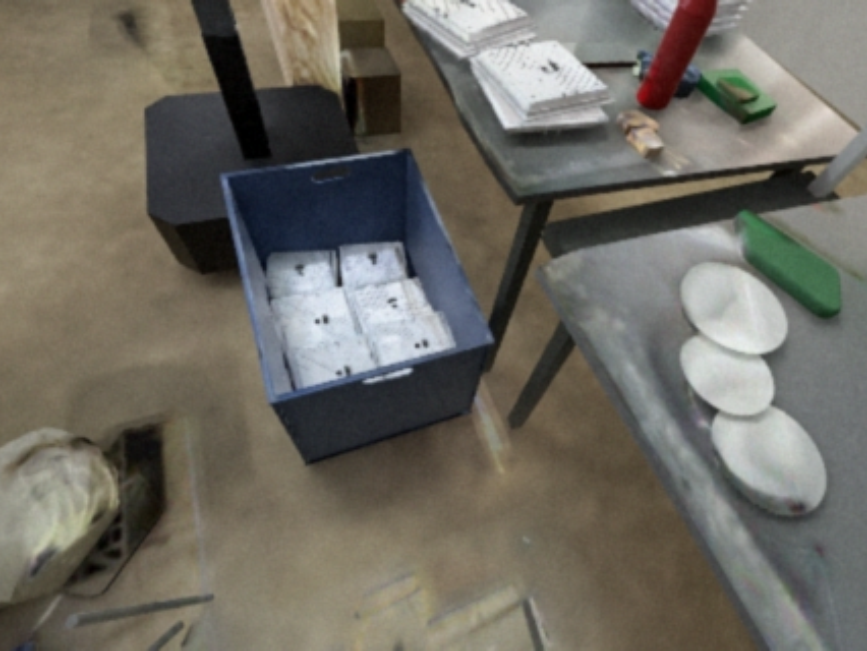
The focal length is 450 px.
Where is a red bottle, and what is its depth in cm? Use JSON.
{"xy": [668, 70], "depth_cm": 82.2}
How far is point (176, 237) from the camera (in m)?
1.246
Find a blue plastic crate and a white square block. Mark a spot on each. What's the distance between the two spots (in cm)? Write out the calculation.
Blue plastic crate: at (349, 208), depth ~ 133.8 cm
White square block: at (332, 312), depth ~ 119.4 cm
Difference in the image plane ~ 31.3 cm
Depth difference = 133.8 - 119.4 = 14.4 cm
Straight-line distance = sqrt(difference in the image plane**2 + depth difference**2) = sqrt(31.3**2 + 14.4**2) = 34.5 cm
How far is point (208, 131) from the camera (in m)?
1.414
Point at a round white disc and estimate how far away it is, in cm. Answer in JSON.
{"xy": [772, 466], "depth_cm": 54.1}
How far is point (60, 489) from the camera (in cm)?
89.4
